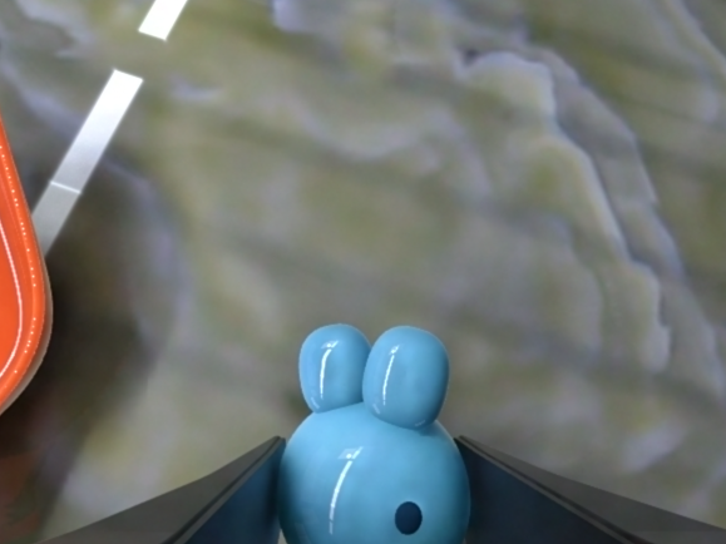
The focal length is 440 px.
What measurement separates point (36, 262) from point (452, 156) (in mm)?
130

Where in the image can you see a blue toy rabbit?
(350, 478)

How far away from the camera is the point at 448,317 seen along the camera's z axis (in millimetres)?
144

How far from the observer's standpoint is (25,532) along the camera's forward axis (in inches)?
4.79

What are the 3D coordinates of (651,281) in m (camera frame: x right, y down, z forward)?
(0.096, 0.003, 0.152)

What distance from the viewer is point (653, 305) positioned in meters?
0.150

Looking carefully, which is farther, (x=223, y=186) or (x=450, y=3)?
(x=450, y=3)

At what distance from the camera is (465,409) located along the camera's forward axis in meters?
0.138

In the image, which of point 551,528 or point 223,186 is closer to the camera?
point 551,528

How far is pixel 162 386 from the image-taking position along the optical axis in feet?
0.434

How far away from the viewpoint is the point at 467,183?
154 millimetres

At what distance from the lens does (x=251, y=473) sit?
7.1 centimetres

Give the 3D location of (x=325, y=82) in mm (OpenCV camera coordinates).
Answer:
(-14, -71, 159)

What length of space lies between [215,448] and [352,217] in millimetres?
82

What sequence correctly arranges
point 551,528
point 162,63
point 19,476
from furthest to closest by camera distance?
point 162,63 > point 19,476 > point 551,528

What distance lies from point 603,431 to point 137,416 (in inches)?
5.49

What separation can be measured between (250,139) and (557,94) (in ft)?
0.377

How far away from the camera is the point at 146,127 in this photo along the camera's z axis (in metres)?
0.150
